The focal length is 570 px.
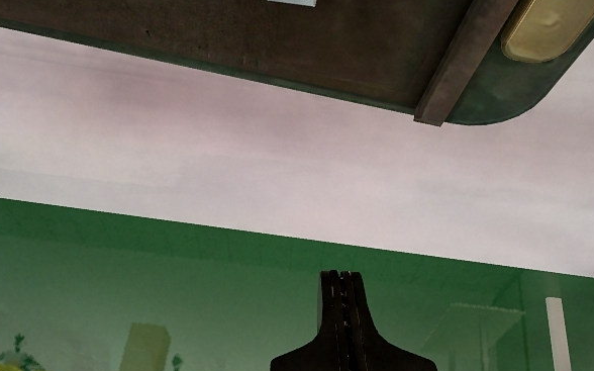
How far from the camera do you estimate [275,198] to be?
722mm

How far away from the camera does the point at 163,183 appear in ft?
2.392

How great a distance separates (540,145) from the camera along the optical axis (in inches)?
22.78

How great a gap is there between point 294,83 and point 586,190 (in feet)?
1.289

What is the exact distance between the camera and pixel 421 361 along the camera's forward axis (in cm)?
11.4

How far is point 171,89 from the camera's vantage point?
0.584m

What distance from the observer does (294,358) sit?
0.374 feet

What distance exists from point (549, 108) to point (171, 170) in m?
0.423

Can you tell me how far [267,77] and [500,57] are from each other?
0.151 metres

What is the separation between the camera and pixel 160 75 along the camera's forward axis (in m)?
0.570

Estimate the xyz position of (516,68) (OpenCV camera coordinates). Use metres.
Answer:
(0.136, -0.072, 0.362)

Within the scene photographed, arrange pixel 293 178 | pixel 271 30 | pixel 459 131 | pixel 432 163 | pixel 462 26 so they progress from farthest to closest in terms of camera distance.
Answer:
pixel 293 178 → pixel 432 163 → pixel 459 131 → pixel 271 30 → pixel 462 26

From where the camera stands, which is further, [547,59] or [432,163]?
[432,163]

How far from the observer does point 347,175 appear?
0.662m

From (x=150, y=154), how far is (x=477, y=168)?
37.3 cm

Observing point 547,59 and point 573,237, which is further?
point 573,237

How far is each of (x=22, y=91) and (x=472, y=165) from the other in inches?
19.37

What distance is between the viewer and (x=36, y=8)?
37.0 cm

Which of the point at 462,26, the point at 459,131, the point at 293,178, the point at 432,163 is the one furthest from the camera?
the point at 293,178

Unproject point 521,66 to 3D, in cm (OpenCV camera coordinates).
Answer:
(13.8, -7.3, 36.0)

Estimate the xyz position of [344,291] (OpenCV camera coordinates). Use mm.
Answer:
(11, 24, 132)

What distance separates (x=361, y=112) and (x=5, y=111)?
1.335ft

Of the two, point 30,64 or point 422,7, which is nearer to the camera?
point 422,7
